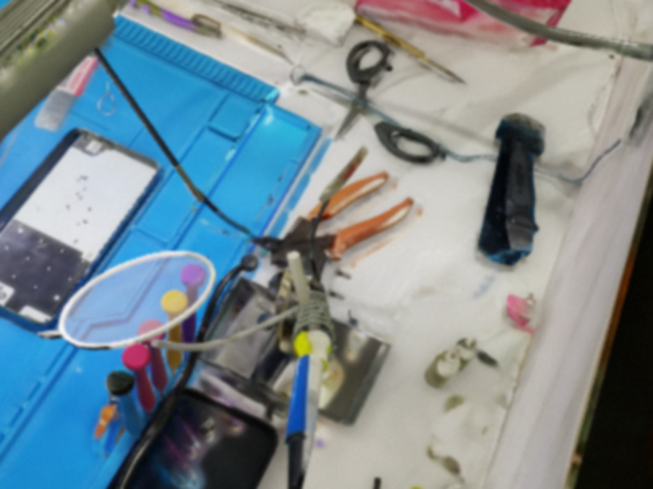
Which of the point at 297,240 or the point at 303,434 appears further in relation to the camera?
the point at 297,240

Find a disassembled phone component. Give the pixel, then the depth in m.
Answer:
(38, 261), 0.555 m

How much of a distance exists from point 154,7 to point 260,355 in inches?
12.99

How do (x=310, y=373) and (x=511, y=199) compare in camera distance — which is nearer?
(x=310, y=373)

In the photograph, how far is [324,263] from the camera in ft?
1.928

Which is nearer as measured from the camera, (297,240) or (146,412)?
(146,412)

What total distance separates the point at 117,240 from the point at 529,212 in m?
0.318

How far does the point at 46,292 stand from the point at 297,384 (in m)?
0.214

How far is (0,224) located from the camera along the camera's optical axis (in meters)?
0.565

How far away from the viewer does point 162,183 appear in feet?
1.985

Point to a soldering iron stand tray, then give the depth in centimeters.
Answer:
(247, 353), 55.1 centimeters

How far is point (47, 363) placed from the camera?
52.1 centimetres

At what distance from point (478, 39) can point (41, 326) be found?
466mm

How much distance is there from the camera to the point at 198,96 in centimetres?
65.7

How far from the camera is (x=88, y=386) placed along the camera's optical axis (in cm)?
52.1

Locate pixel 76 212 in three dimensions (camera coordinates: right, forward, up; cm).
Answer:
(-18.0, 58.0, 2.3)

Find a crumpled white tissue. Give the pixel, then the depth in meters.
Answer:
(332, 20), 0.704 meters

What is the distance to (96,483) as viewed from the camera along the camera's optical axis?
484 millimetres

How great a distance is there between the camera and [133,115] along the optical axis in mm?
636

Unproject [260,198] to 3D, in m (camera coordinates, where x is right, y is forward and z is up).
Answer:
(-0.051, 0.617, 0.036)
